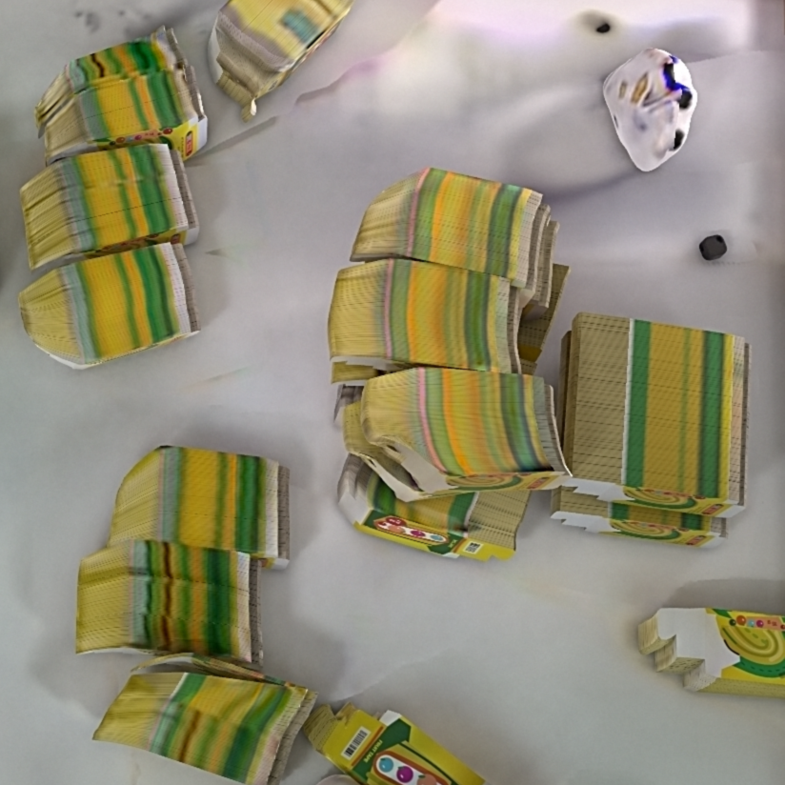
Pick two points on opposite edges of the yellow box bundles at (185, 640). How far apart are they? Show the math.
Physical span ≈ 18.4 cm
Endpoints: (76, 631), (261, 647)
Apparent span = sqrt((261 - 76)^2 + (647 - 631)^2) = 186 px
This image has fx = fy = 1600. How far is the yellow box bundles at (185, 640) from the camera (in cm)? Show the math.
Distance = focal length * physical span / apparent span = 1600 * 18.4 / 186 = 158.3 cm
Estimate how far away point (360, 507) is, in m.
1.646
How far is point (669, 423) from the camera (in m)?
1.615
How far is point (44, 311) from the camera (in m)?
1.657
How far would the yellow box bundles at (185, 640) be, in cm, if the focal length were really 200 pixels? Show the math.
Distance = focal length * physical span / apparent span = 200 * 18.4 / 186 = 19.8 cm
